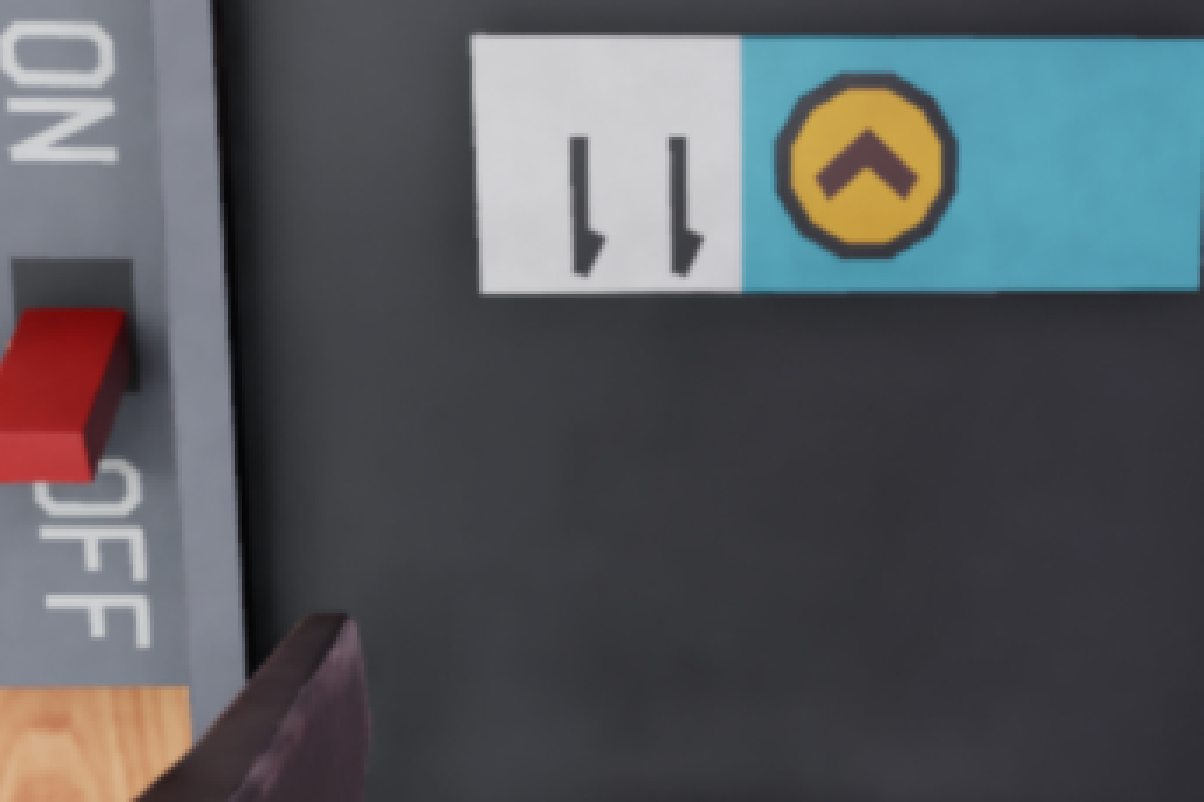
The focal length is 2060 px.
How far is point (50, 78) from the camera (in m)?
0.237
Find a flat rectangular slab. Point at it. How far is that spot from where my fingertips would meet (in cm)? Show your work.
Where the fingertips would meet: at (866, 754), depth ≈ 18.9 cm
Flat rectangular slab: at (761, 141), depth ≈ 21.2 cm
Ahead = object depth - fingertip depth = 21.2 - 18.9 = 2.3 cm
Right of the fingertips ≈ -1.1 cm
Down from the fingertips ≈ -6.1 cm
Total distance = √(ahead² + right² + down²) = √(2.3² + (-1.1)² + (-6.1)²) = 6.6 cm
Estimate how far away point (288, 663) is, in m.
0.172
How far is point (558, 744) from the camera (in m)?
0.229
